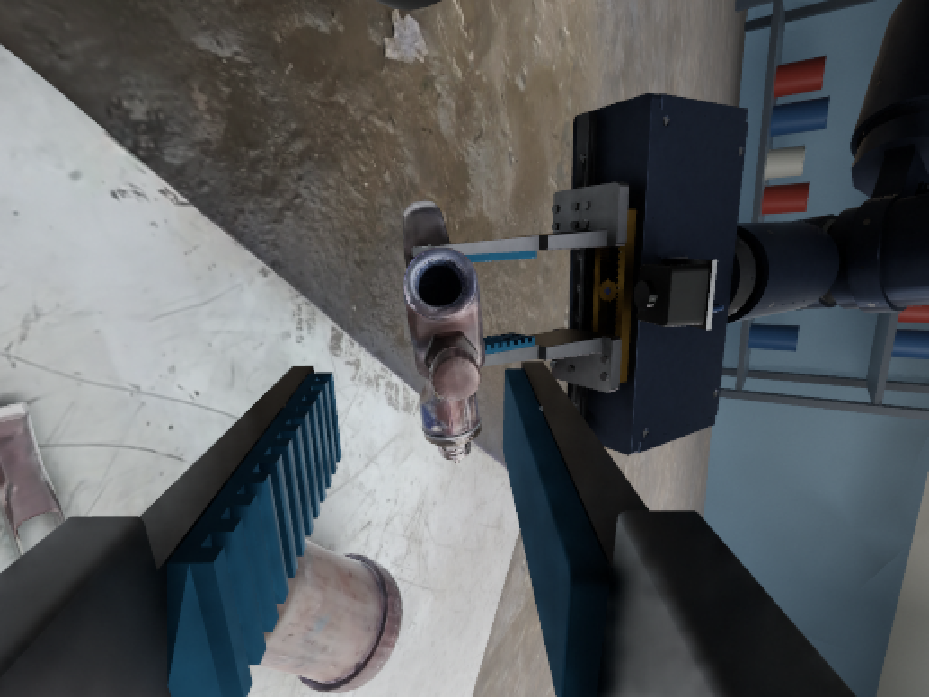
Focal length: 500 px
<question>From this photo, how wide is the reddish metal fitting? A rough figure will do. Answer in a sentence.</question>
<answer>A grasp on the reddish metal fitting requires a jaw opening of about 0.01m.</answer>
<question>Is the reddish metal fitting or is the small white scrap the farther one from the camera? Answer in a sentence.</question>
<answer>In terms of distance to the camera, between the reddish metal fitting and the small white scrap the larger belongs to the small white scrap.</answer>
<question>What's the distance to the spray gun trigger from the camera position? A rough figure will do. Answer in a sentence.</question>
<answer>The estimated depth of the spray gun trigger from the camera is 0.24m.</answer>
